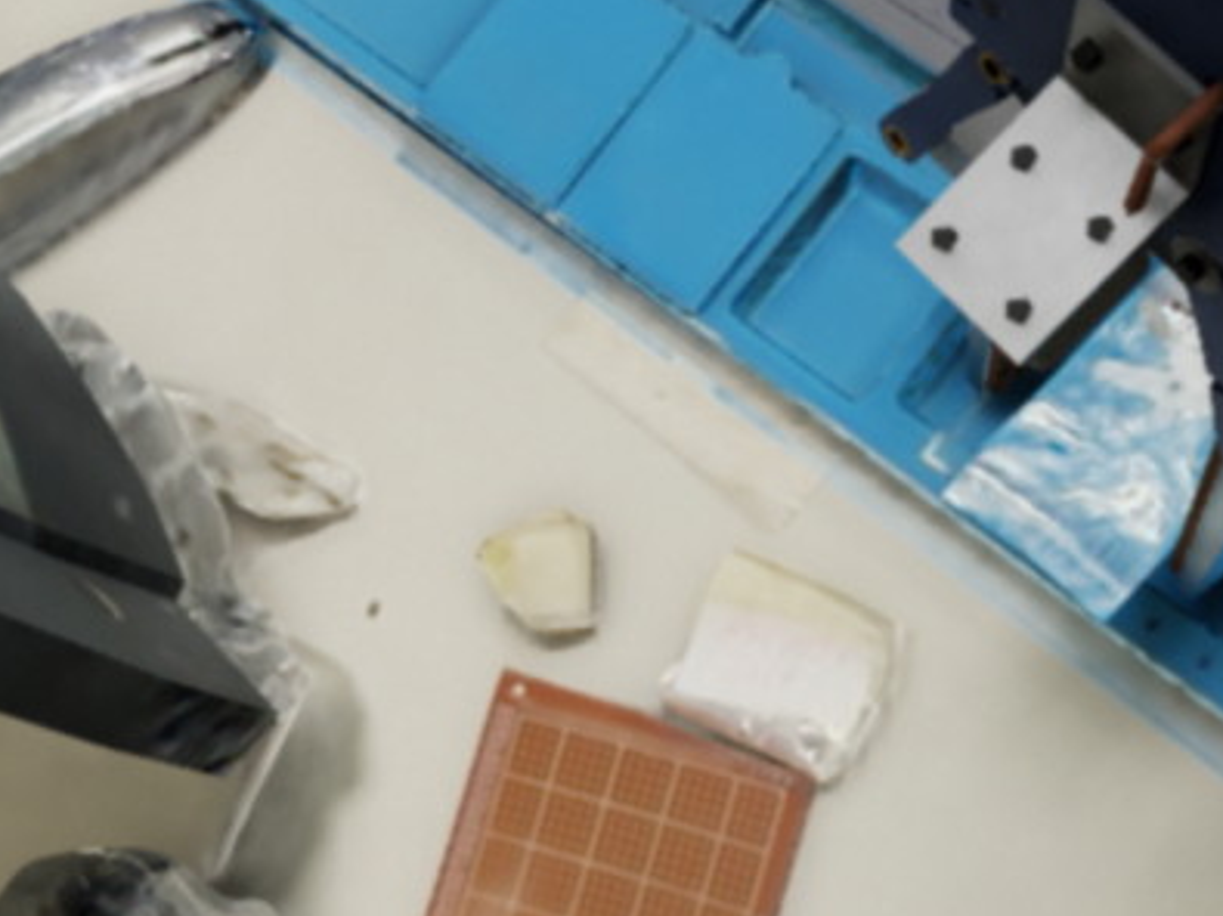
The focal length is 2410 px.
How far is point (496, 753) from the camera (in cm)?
49.8
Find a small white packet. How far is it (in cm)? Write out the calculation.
Position in the image: (775, 632)
Endpoints: (699, 619), (879, 711)
Size in pixels = sqrt((879 - 699)^2 + (711 - 619)^2) = 202 px
Physical size: about 4.1 cm
Depth = focal length * physical size / size in pixels = 2410 * 4.1 / 202 = 48.9 cm
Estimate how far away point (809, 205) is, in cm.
48.7
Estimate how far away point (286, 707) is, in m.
0.474
